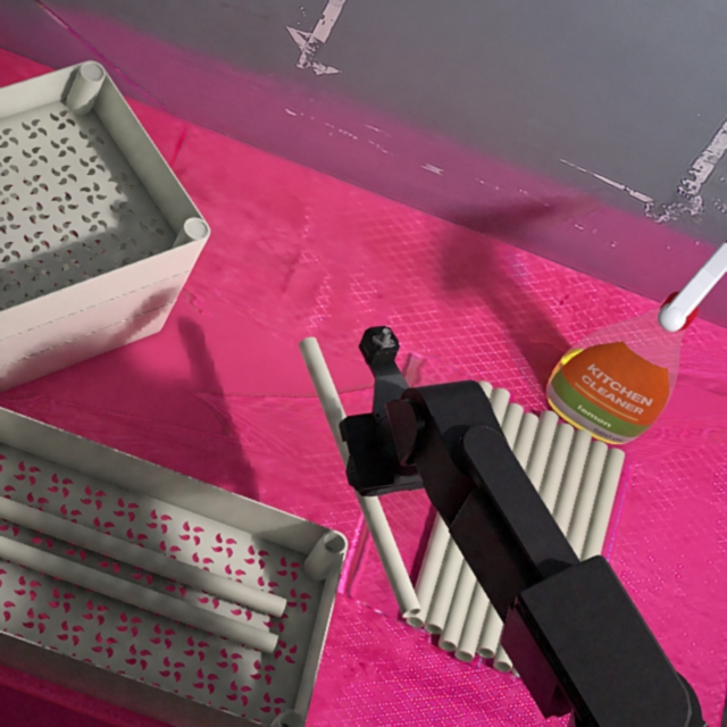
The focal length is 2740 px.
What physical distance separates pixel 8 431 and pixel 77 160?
0.869ft

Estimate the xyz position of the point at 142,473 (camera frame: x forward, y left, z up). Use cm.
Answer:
(244.6, 19.7, -9.8)

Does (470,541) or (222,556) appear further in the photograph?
(222,556)

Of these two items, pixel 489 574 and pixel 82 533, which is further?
pixel 82 533

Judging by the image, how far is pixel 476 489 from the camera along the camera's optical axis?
2213 mm

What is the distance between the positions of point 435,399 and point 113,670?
0.36 m

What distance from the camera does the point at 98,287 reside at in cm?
241.1

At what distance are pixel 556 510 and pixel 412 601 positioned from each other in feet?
0.91

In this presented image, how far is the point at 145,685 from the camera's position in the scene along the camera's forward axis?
7.598 ft

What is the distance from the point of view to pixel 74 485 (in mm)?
2453

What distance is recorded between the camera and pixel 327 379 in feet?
8.13

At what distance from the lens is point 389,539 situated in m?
2.41

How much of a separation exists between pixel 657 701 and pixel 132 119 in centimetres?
76.7

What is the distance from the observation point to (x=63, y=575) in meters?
2.39

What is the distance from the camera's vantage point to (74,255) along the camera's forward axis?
8.066ft

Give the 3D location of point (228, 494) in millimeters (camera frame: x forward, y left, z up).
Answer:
(2447, 120, -117)

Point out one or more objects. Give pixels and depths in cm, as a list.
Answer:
- white container [155, 187]: 251.4 cm
- white plastic tube [375, 517]: 241.4 cm
- white perforated tray [272, 537]: 248.8 cm
- spray bottle [625, 379]: 260.4 cm

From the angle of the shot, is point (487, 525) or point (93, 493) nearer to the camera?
point (487, 525)
